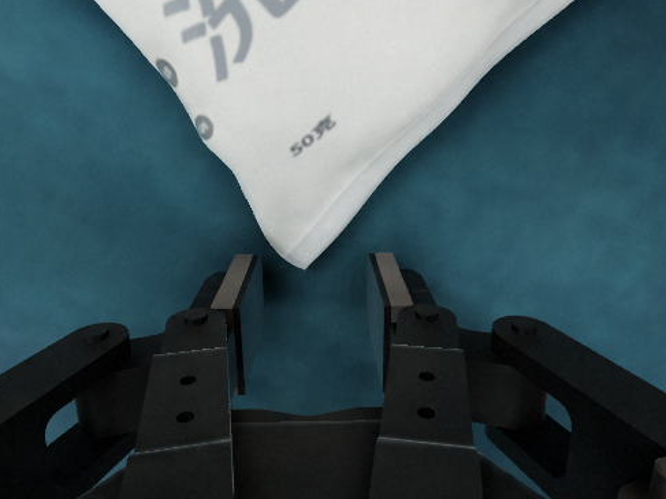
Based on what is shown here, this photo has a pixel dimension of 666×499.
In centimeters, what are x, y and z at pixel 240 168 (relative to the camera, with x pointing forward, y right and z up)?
(13.7, -2.3, 2.0)

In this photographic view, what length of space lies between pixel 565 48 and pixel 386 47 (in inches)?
2.48

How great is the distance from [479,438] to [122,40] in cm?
15.9

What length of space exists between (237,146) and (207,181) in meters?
0.03

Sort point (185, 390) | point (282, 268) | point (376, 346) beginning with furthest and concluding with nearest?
point (282, 268), point (376, 346), point (185, 390)

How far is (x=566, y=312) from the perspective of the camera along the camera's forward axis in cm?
17.0

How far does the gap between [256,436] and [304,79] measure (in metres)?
0.07

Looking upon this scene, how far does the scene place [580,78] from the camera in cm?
15.1

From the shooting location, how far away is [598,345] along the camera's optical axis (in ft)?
0.57

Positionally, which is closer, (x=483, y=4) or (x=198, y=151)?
(x=483, y=4)

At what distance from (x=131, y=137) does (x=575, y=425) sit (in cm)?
12.7

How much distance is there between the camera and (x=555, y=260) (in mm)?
165

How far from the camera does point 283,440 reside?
0.08 m

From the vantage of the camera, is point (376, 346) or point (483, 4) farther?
point (376, 346)

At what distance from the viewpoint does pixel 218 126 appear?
128 millimetres

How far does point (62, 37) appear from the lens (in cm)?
14.4

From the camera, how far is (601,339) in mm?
172

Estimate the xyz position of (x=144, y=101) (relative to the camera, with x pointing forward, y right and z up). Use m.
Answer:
(0.150, -0.052, 0.041)

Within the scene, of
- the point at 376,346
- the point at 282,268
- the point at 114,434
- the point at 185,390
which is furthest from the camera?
the point at 282,268

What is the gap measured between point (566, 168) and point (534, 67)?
1.20 inches

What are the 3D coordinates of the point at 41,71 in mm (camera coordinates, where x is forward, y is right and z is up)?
(147, -79, 48)

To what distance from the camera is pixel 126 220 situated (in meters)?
0.16

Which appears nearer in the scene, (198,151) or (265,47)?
(265,47)
